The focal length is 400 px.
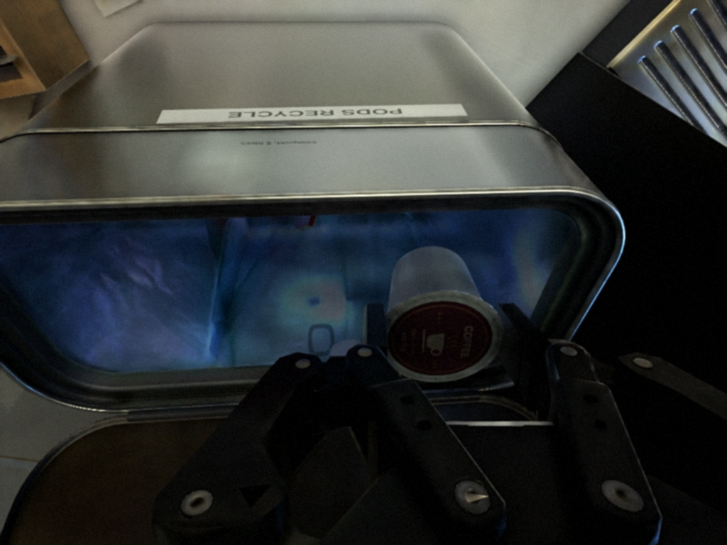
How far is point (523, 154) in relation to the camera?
13.8 centimetres

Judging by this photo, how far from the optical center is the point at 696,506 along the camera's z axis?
0.08 m

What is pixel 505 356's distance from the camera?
0.15 metres

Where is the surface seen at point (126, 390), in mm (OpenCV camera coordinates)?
(-114, 57, 193)

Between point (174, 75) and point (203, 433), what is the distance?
0.17 m

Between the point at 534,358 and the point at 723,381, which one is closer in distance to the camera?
the point at 534,358

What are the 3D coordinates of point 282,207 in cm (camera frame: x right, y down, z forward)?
(-2.5, -2.0, 12.4)

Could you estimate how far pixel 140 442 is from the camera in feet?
0.61

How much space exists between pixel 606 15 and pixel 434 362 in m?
0.28

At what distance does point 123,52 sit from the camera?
0.706ft

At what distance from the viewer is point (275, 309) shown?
0.744 feet

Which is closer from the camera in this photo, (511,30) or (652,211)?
(652,211)

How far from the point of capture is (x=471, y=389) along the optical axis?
0.20m

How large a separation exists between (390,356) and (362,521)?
9.6 cm

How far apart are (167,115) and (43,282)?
9.6cm

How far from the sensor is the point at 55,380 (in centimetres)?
18.3

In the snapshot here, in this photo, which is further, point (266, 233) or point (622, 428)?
point (266, 233)
